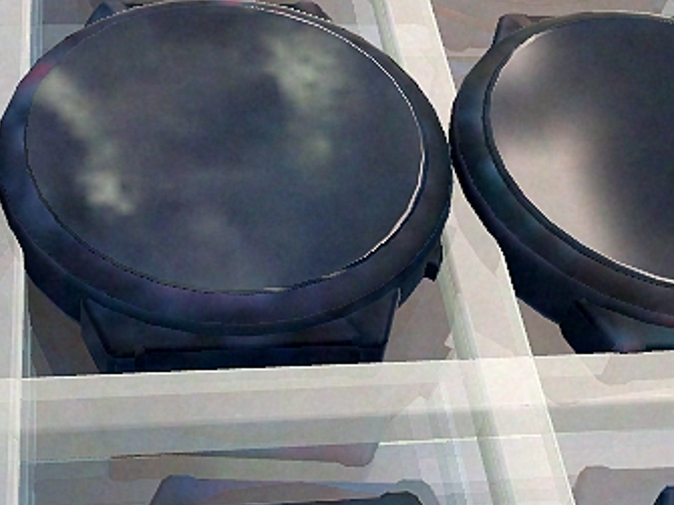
(1) I want to know how far the watch @ (x=212, y=214) is from the camera. No need to be exact.
Solution: About 15 centimetres.
(2) pixel (x=252, y=87) further than 20 centimetres from cam
Solution: no
(3) Work out whether pixel (x=652, y=25) or pixel (x=143, y=222) is the more distant one.
Solution: pixel (x=652, y=25)
(4) the camera and pixel (x=242, y=248) less than 30 centimetres apart?
Solution: yes
(5) From this vantage point, how far off is pixel (x=182, y=145)? No need to be exact.
Solution: 15 centimetres or so.
